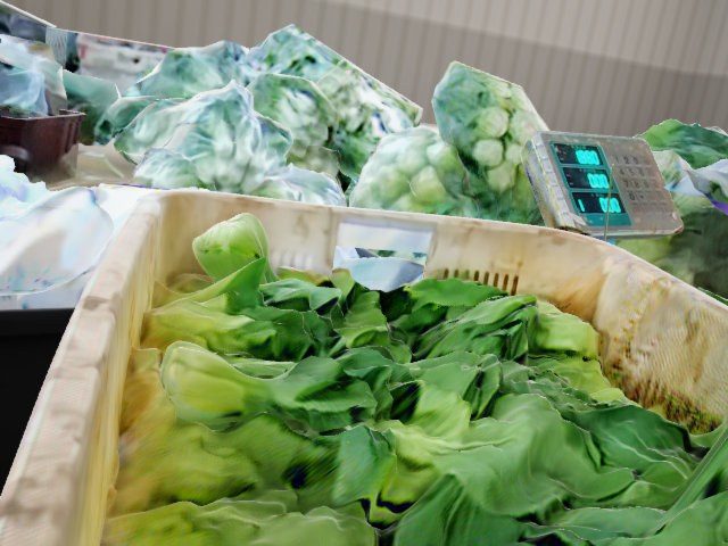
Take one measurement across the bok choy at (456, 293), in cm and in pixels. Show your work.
Physical size ≈ 9.1 cm
Endpoints: (408, 297), (501, 290)
Size in the image = √((501 − 408)² + (297 − 290)²) = 93 px
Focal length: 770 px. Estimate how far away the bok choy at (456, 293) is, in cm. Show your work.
Depth = focal length × physical size ÷ size in the image = 770 × 9.1 ÷ 93 = 75.3 cm
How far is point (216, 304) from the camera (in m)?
0.579
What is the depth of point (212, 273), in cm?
67.5
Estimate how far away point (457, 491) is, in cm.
46.1
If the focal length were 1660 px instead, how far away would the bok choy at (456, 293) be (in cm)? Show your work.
Depth = focal length × physical size ÷ size in the image = 1660 × 9.1 ÷ 93 = 162.4 cm
